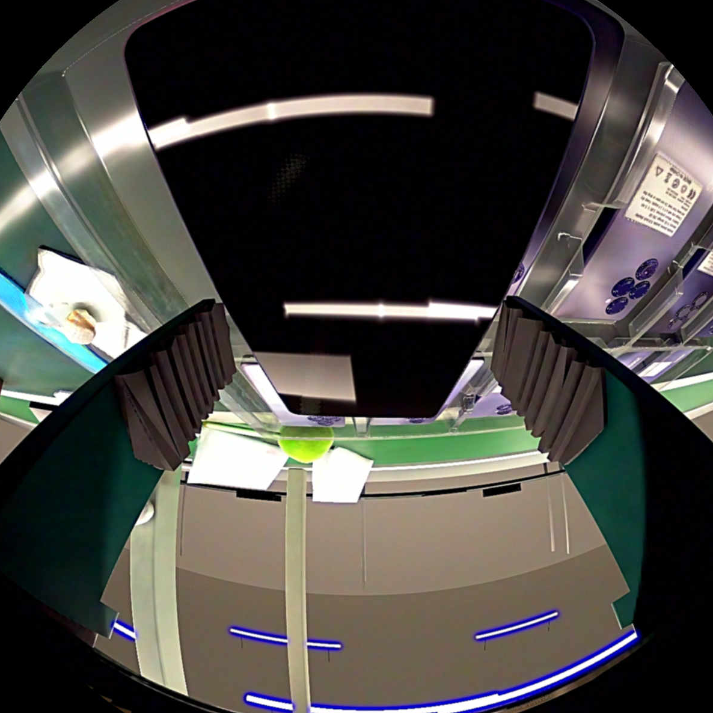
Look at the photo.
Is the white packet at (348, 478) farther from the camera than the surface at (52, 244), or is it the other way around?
The white packet at (348, 478).
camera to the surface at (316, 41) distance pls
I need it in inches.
1.0in.
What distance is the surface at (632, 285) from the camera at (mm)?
121mm.
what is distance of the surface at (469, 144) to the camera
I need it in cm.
3.8cm.
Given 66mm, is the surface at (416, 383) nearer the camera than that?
No.
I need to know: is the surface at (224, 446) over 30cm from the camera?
Yes.
